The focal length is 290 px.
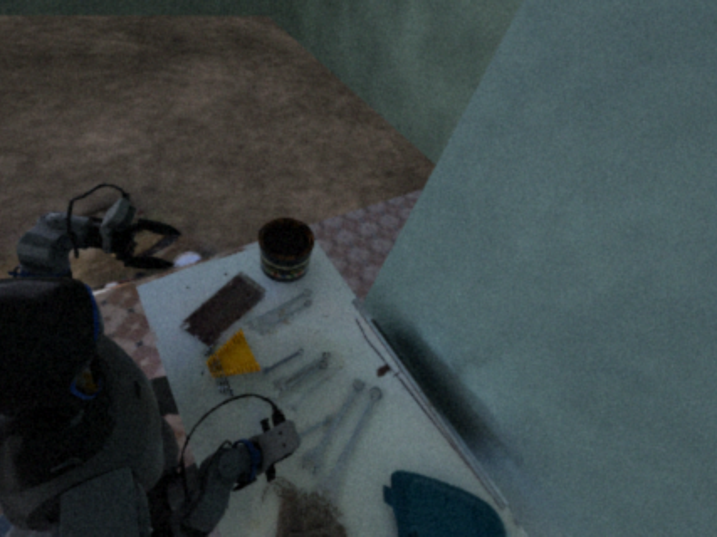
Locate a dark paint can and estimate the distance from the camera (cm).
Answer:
(284, 254), 77.0 cm

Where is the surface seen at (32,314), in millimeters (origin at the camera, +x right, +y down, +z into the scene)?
(-256, 37, 209)

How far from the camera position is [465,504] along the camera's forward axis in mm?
560

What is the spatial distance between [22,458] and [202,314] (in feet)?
1.484

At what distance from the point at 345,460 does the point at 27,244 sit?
0.693m

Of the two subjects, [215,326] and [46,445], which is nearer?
[46,445]

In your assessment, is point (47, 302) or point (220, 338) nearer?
point (47, 302)

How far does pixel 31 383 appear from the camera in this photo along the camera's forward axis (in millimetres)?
205

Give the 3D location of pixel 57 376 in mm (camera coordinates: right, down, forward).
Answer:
(-243, 88, 216)

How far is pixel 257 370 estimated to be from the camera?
671mm

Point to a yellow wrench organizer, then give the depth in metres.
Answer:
[239, 358], 0.679 metres

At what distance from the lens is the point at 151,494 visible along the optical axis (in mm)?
569

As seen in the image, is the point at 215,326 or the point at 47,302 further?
the point at 215,326

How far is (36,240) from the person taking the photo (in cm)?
42.8

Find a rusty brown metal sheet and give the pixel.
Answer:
(242, 299)

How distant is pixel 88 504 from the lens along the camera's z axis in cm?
27.9

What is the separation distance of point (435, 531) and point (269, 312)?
57.2 cm

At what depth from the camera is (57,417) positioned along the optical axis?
0.936ft

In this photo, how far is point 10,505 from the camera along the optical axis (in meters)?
0.264

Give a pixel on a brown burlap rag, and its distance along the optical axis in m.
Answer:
(293, 516), 0.534 m
